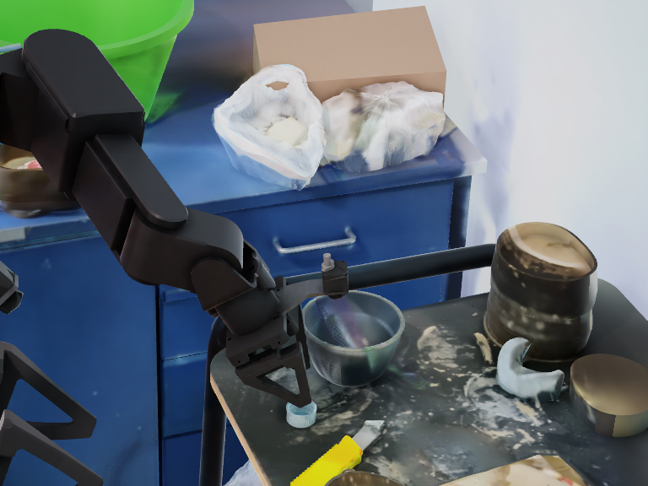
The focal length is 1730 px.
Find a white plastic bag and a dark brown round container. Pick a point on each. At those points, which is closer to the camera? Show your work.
White plastic bag: at (243, 133), depth ≈ 216.7 cm
Dark brown round container: at (553, 317), depth ≈ 185.6 cm
Compare the depths: 185.6 < 216.7
Closer: dark brown round container
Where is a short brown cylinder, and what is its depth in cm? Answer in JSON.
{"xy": [599, 394], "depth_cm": 178.6}
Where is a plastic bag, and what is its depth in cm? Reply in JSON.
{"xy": [370, 132], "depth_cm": 222.9}
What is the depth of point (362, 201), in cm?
225.3
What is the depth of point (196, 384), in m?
2.327
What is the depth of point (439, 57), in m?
2.374
